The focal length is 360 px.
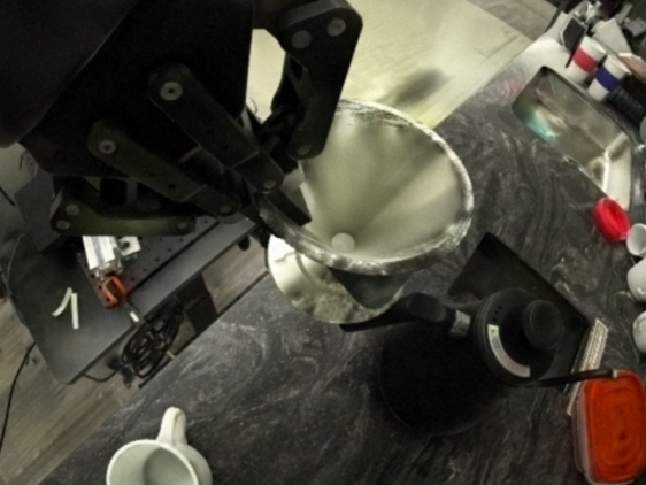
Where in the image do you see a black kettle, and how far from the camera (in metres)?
[523, 320], 0.220 metres

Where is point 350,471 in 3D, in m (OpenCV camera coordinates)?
(0.027, 0.238, 0.317)

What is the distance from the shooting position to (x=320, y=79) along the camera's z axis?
0.096 m

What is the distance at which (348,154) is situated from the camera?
0.665 feet

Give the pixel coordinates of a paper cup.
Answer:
(574, 71)

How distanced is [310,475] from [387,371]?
136 millimetres

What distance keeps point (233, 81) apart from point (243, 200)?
61 mm

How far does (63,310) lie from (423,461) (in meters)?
0.550

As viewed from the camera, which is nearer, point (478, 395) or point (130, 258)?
point (478, 395)

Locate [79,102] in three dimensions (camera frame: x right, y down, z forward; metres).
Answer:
(-0.065, -0.037, 0.075)

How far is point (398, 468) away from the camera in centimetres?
32.4

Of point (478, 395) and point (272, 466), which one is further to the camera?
point (272, 466)

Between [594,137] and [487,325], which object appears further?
[594,137]

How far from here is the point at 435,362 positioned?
0.289m

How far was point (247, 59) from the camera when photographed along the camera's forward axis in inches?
3.38

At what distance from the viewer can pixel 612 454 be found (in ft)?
0.982

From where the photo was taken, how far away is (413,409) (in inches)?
12.30

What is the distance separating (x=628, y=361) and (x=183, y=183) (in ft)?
2.242

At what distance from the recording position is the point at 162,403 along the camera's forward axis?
0.321m
